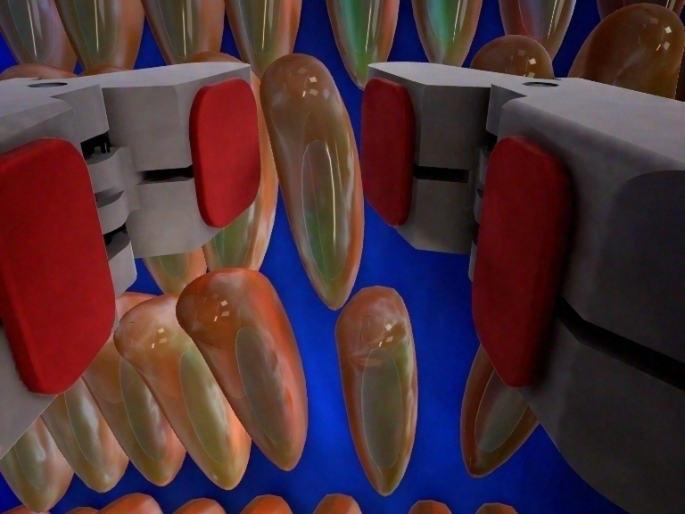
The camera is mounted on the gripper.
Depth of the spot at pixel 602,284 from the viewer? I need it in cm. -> 5.1 centimetres
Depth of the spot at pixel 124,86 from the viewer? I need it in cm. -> 9.6 centimetres
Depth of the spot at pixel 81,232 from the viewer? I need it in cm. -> 7.0 centimetres
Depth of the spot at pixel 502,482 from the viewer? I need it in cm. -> 22.0 centimetres
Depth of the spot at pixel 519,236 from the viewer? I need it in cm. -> 6.2 centimetres
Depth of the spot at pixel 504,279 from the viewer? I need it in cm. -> 6.8 centimetres
